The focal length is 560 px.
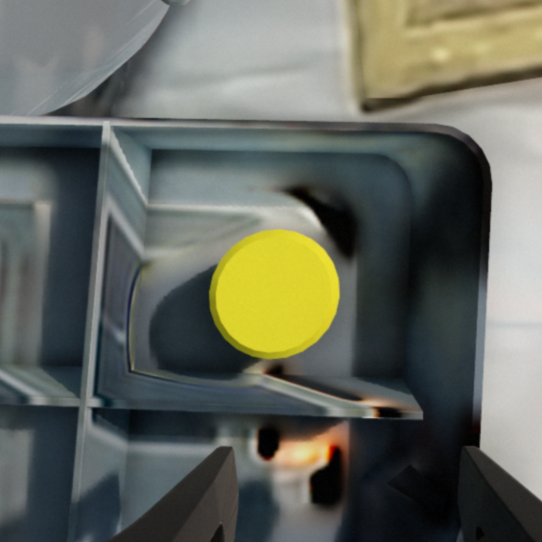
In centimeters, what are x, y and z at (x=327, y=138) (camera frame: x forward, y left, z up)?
(14.5, -1.5, 3.4)

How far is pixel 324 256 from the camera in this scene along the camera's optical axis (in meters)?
0.138

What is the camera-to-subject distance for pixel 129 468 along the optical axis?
0.171 m

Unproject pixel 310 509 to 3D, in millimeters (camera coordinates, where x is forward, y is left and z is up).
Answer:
(166, -12, -71)

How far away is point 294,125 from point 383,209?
0.045 meters

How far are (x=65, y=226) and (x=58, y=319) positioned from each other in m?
0.028

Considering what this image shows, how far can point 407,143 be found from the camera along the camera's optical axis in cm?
14.7

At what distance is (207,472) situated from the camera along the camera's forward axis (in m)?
0.099

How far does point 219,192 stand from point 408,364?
0.075 metres

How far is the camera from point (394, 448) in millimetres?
164

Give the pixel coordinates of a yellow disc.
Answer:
(290, 304)

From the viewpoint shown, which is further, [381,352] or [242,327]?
[381,352]

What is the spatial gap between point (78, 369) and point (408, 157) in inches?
4.48

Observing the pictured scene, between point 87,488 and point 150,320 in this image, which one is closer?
point 87,488

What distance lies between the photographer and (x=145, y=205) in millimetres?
170

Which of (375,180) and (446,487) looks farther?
(375,180)

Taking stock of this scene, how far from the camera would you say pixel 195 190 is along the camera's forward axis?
17.1 cm

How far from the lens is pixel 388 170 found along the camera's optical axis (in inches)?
6.55
